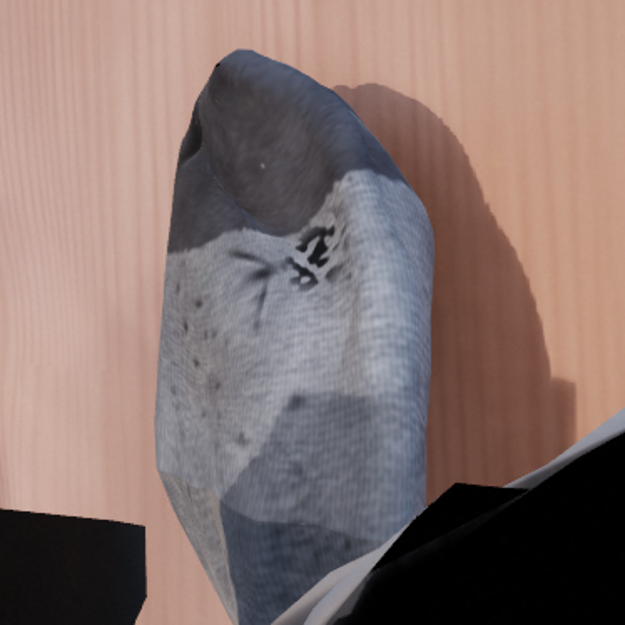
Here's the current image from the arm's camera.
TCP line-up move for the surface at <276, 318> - 11 millimetres left, then 32 millimetres up
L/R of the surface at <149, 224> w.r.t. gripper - left
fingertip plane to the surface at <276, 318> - 9 millimetres
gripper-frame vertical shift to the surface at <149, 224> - 45 millimetres up
